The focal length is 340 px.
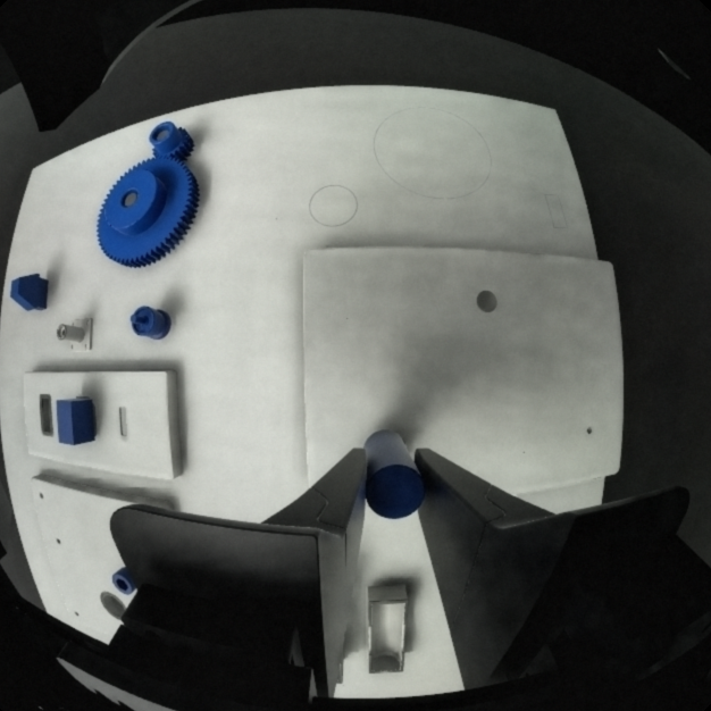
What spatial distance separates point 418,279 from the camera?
0.13 m

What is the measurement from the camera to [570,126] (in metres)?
0.16

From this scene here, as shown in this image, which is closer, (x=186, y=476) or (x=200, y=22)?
(x=186, y=476)

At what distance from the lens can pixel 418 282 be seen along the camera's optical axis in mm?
133

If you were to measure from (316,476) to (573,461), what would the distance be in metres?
0.11

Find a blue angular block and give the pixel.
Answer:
[23,286]

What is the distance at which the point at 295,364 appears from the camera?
145 mm

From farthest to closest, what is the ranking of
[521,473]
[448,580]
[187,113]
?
1. [187,113]
2. [521,473]
3. [448,580]

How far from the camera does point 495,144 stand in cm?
15.1

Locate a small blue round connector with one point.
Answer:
[155, 321]

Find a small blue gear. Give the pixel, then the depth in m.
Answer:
(174, 139), 0.136 m

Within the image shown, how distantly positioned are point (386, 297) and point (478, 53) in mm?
205

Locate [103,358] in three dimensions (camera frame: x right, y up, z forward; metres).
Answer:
(-0.132, -0.001, 0.146)

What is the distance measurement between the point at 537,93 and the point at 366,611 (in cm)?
32.9

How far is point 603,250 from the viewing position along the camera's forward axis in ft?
0.51

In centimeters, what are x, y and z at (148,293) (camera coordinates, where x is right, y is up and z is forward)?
(-10.3, 3.1, 14.8)

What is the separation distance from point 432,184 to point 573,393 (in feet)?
0.39

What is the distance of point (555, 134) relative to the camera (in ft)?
0.50

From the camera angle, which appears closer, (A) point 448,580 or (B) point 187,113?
(A) point 448,580

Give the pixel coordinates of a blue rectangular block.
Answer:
[80, 431]

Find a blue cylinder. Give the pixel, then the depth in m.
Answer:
[389, 466], 0.085 m

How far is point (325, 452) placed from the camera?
13.0 centimetres
